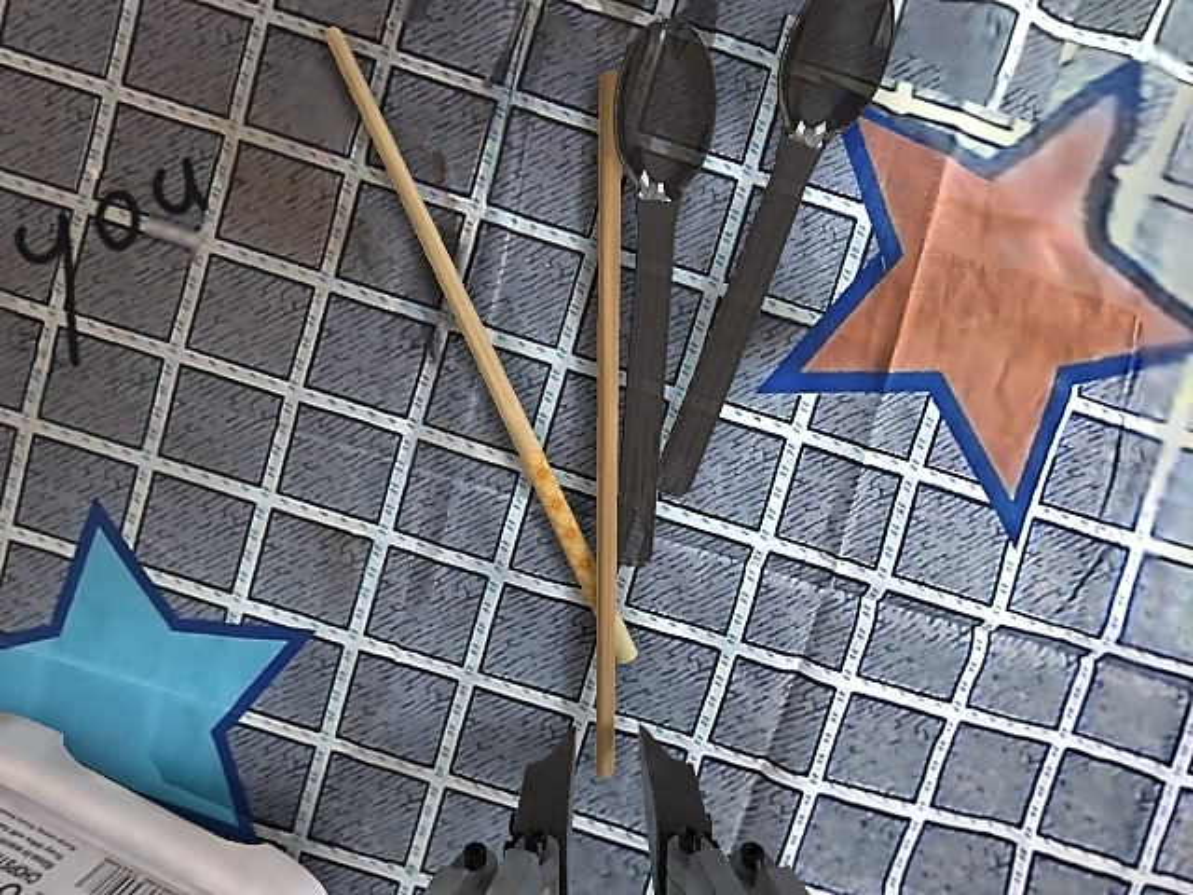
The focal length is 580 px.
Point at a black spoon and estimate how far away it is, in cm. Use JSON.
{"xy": [668, 109], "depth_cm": 20.1}
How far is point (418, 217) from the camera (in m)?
0.199
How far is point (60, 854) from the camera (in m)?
0.185
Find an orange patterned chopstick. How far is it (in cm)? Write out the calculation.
Location: (448, 284)
Edges: (329, 28), (596, 591)
Span in pixels = sqrt((596 - 329)^2 + (591 - 28)^2) = 623 px
Physical span ≈ 21.1 cm
Distance from the camera = focal length * physical span / span in pixels = 580 * 21.1 / 623 = 19.6 cm
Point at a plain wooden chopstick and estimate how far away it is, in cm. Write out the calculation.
Location: (604, 690)
Edges: (606, 777), (610, 70)
Span in pixels = sqrt((610 - 606)^2 + (777 - 70)^2) = 707 px
Physical span ≈ 23.9 cm
Distance from the camera = focal length * physical span / span in pixels = 580 * 23.9 / 707 = 19.6 cm
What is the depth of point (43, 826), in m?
0.190
